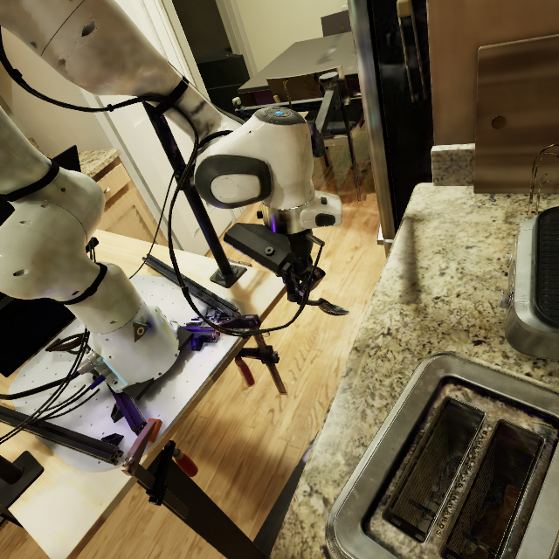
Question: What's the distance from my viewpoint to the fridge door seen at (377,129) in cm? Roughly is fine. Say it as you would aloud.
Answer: one hundred eight centimetres

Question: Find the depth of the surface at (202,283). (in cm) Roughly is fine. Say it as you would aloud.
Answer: one hundred eight centimetres

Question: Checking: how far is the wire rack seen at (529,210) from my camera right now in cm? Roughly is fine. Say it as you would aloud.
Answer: eighty-eight centimetres

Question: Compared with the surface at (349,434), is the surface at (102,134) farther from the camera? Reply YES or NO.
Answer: YES

